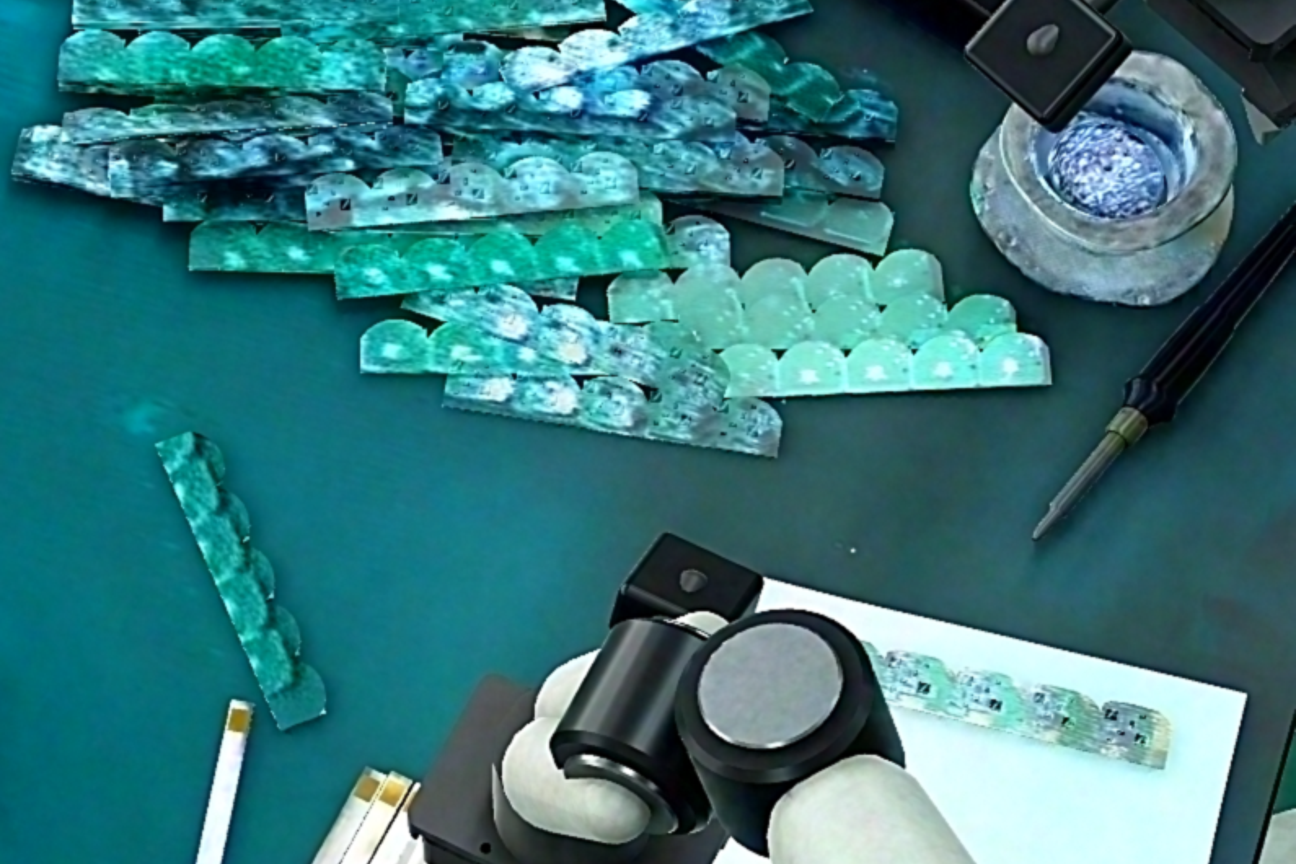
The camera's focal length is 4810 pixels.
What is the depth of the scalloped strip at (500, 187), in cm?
192.7
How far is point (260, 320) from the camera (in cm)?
192.3
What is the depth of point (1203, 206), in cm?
188.6
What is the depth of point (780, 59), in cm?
195.7
